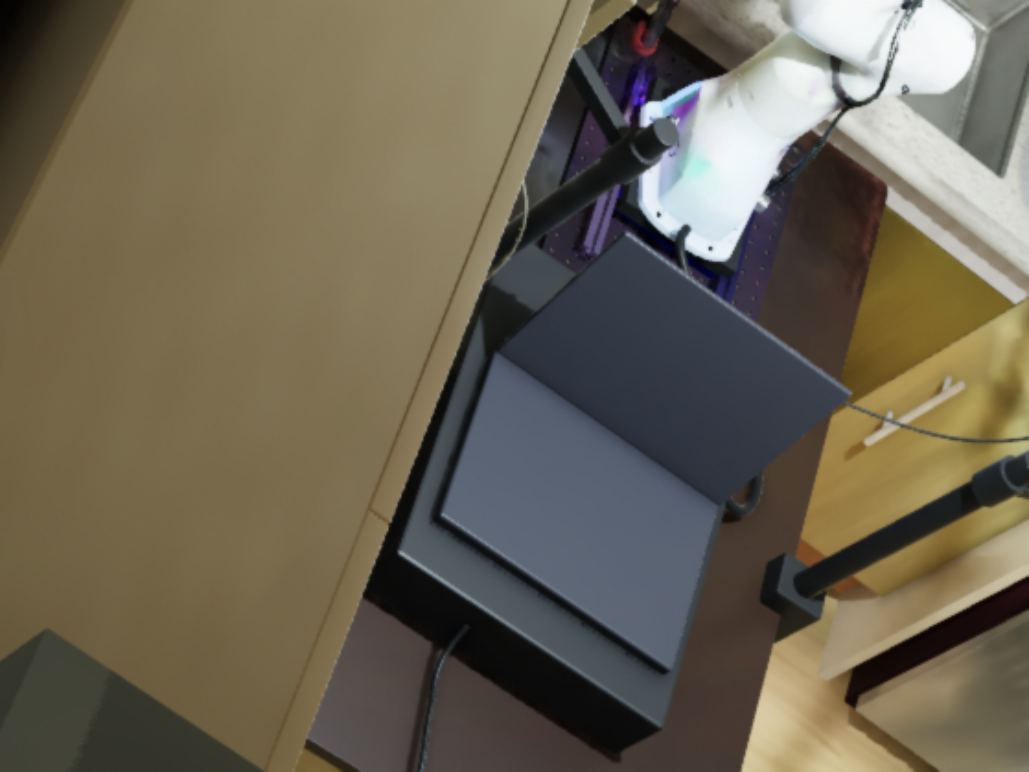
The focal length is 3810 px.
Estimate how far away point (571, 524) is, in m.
4.201
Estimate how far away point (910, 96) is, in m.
5.241
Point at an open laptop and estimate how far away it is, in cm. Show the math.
Pixel: (672, 387)
Edges: (530, 586), (722, 298)
Size in the image = sqrt((722 - 530)**2 + (586 - 298)**2) = 346 px
True size ~ 37.8 cm
Distance from the camera = focal length * true size / size in the image = 3810 * 37.8 / 346 = 416.2 cm
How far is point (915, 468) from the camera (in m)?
5.422
